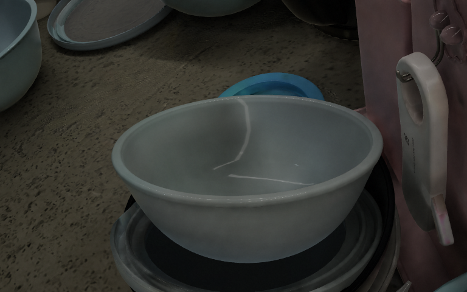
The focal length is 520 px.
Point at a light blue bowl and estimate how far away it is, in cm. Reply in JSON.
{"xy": [215, 163], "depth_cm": 35.7}
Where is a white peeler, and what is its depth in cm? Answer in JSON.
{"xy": [419, 112], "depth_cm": 23.6}
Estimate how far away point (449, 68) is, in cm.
22.0
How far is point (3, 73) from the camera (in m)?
0.54
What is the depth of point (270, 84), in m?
0.49
